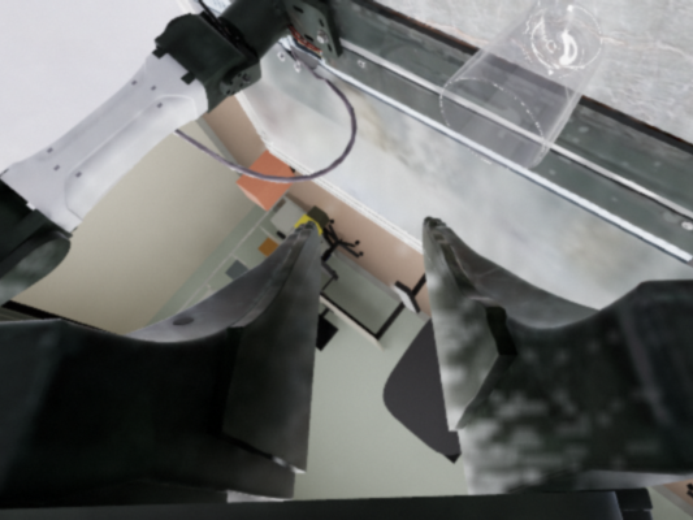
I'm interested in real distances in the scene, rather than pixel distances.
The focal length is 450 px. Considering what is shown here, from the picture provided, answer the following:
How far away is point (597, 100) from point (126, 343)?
1.299 ft

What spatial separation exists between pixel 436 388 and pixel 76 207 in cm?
180.6

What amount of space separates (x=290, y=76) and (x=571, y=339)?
0.72 meters

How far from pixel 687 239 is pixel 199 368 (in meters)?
0.46

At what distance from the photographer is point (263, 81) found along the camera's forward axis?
0.79 metres

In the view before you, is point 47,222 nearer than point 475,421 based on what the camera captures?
No

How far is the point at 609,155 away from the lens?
0.38 meters

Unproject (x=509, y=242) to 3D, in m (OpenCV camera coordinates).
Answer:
(0.233, -0.025, 0.640)

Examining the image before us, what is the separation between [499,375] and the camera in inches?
2.72

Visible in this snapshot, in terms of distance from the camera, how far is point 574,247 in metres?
0.53

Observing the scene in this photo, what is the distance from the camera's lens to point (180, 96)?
1.535 feet

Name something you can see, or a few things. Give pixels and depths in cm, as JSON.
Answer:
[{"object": "clear cup", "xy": [520, 124], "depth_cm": 34.2}]

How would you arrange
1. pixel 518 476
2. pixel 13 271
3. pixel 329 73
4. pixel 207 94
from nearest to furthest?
pixel 518 476 → pixel 13 271 → pixel 207 94 → pixel 329 73

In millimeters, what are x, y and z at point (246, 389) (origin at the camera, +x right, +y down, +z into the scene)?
(-16, 21, 73)

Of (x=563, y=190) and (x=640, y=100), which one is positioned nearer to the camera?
(x=640, y=100)

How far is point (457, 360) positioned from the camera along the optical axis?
0.10m

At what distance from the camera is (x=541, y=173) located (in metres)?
0.46

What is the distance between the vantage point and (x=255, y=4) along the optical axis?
511 millimetres
